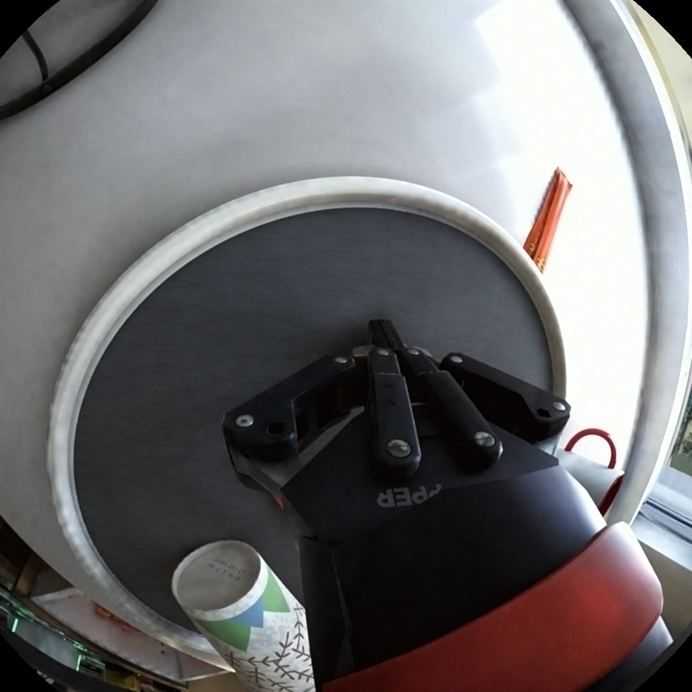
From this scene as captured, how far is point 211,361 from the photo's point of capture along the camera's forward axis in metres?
0.144

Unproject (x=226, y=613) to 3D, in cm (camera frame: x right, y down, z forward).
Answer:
(-6.2, 13.8, 10.9)

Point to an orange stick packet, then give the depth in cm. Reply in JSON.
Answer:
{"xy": [545, 238], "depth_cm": 23.9}

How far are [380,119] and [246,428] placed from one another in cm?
20.1

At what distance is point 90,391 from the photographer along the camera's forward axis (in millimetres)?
121

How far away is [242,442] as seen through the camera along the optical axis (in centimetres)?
8.2

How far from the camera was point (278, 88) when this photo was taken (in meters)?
0.140

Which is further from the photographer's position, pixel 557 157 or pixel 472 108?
pixel 557 157

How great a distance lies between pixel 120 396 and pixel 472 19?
438mm

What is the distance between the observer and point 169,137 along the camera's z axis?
0.413ft

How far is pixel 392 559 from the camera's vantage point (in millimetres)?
39

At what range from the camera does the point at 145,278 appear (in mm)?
116

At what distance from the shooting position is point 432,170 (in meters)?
0.190

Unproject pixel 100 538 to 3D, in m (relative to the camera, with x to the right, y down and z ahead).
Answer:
(-0.164, 0.128, 0.132)

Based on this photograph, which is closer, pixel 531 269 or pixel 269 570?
pixel 269 570

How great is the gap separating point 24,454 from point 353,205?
0.271m

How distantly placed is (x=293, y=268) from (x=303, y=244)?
0.013m

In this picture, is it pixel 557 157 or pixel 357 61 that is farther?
pixel 557 157
